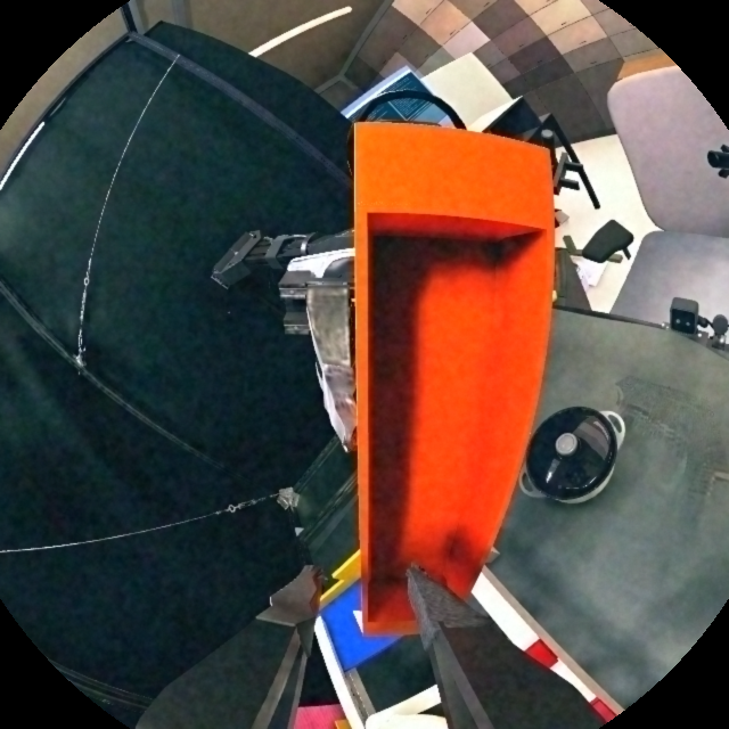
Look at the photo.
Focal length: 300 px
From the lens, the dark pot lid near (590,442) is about 260 millimeters away.
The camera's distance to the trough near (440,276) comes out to 97 millimeters.
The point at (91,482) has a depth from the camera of 322 millimeters.
